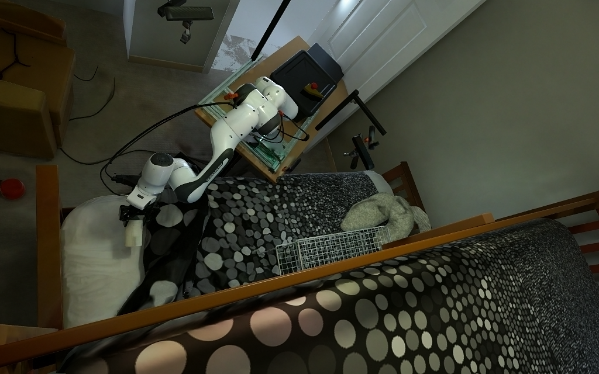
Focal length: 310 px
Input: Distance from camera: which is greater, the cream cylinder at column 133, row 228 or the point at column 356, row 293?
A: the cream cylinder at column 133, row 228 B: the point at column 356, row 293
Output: A
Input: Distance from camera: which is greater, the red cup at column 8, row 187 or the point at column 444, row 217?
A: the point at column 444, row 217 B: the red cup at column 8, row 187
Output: A
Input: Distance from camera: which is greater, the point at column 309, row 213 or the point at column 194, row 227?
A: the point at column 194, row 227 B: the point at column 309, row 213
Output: B
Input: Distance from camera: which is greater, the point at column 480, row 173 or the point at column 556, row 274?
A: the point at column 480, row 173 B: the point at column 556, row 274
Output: A
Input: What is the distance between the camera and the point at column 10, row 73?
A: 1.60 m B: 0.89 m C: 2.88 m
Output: A
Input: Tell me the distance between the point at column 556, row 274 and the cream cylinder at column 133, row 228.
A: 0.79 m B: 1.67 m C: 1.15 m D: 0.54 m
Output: B
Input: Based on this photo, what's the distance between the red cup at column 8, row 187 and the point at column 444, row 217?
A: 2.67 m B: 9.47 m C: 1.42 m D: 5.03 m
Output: A
